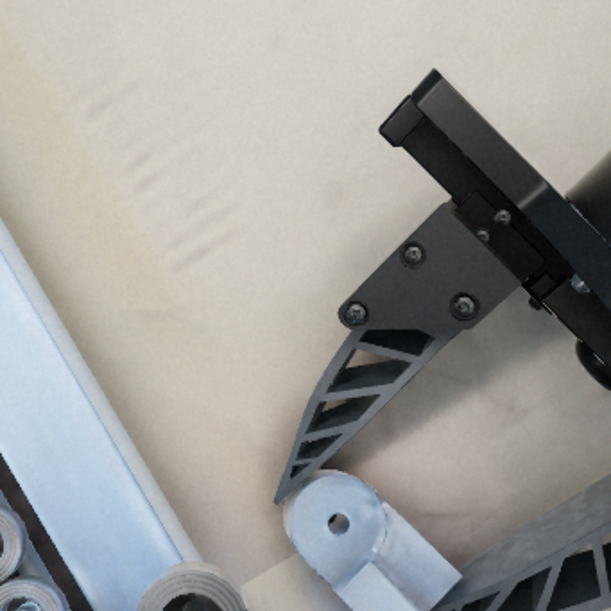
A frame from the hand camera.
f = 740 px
[INFO] distance camera to the steel tray at (51, 418): 17.3 cm
[INFO] the spot at (507, 239) z distance from camera: 16.4 cm
[INFO] camera-to-spot at (49, 362) distance: 17.5 cm
